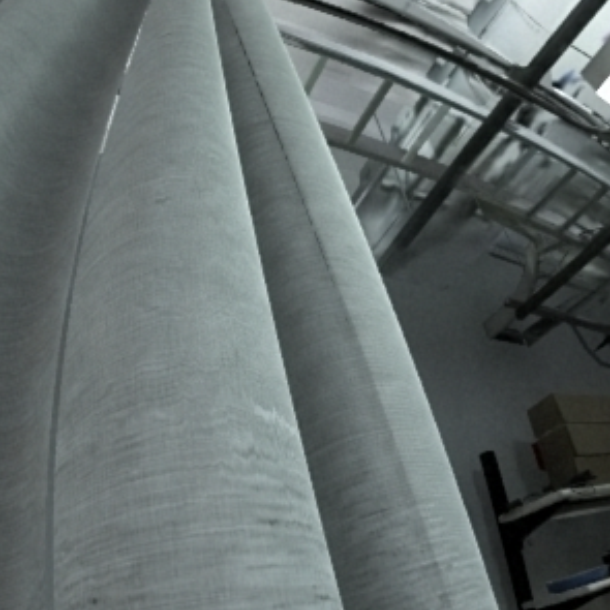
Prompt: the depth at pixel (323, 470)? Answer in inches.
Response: 8.0 in

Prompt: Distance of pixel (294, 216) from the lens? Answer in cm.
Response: 28.8 cm

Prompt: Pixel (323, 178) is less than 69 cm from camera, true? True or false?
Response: True

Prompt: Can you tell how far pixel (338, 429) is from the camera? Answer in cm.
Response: 20.9 cm

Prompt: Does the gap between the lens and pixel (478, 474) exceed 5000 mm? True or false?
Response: False

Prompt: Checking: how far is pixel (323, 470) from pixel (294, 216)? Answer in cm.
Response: 14.4 cm

